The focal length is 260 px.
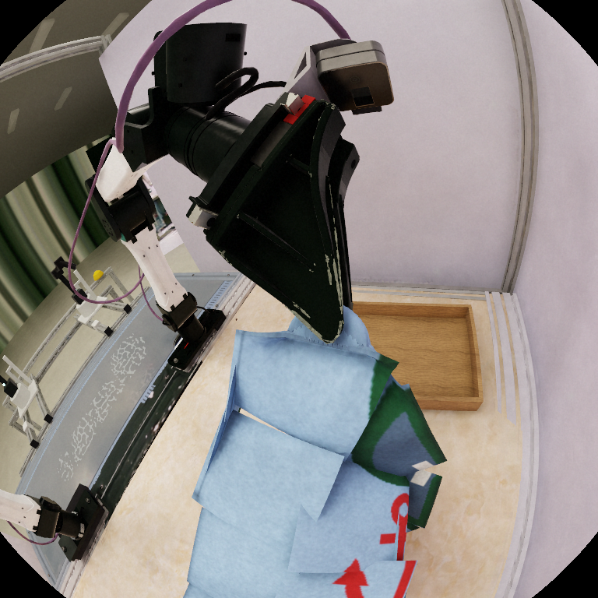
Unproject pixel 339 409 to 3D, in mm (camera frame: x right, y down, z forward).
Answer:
(23, 62, 137)

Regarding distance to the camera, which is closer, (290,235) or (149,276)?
(290,235)

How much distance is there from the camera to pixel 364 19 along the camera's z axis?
26.4cm

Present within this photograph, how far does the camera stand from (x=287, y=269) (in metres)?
0.134

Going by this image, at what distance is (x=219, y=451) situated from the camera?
16.1cm

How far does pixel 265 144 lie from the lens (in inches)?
4.83

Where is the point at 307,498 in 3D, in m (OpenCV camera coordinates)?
(0.005, 0.123, 0.129)

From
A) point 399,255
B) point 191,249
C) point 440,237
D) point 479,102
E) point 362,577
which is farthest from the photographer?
point 191,249

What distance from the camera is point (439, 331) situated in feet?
1.613

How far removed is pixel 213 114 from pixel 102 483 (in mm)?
738

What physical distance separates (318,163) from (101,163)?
1.122 ft

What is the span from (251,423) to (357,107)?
0.226 m

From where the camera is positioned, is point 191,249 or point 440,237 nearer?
point 440,237

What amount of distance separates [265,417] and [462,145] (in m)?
0.552

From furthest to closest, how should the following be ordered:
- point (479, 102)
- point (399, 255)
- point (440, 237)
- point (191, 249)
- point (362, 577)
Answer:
point (191, 249) → point (399, 255) → point (440, 237) → point (479, 102) → point (362, 577)

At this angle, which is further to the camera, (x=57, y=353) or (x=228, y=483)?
(x=57, y=353)

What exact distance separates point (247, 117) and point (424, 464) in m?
0.671

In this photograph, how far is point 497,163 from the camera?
14.34 inches

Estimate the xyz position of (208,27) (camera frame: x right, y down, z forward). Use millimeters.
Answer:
(-54, -163, 88)

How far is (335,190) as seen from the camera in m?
0.148

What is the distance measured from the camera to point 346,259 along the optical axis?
0.480 ft

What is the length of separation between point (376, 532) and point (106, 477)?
63.4 cm

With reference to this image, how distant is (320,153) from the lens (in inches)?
4.47
